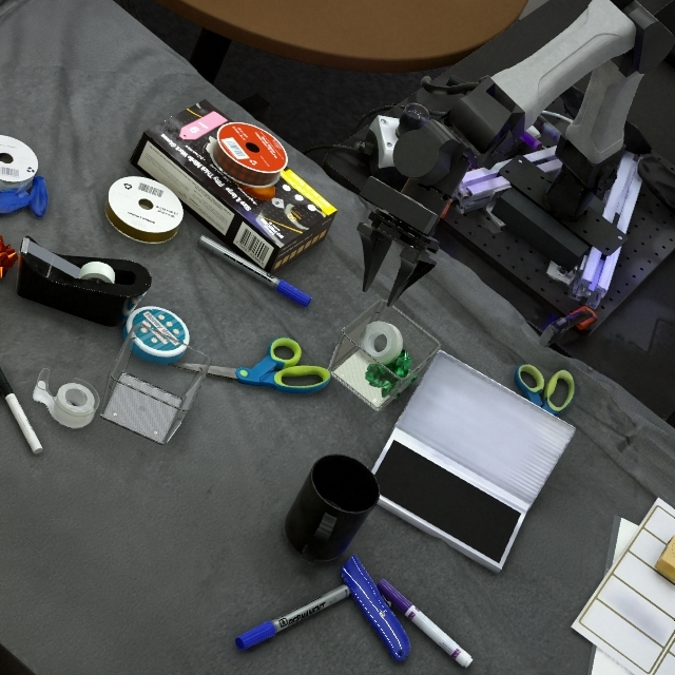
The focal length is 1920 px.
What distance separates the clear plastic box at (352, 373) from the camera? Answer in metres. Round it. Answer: 2.4
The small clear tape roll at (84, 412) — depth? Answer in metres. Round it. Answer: 2.2
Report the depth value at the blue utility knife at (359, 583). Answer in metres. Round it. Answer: 2.2
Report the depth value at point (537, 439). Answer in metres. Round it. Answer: 2.4
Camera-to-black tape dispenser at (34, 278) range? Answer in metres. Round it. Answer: 2.3
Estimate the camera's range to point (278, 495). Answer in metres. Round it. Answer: 2.2
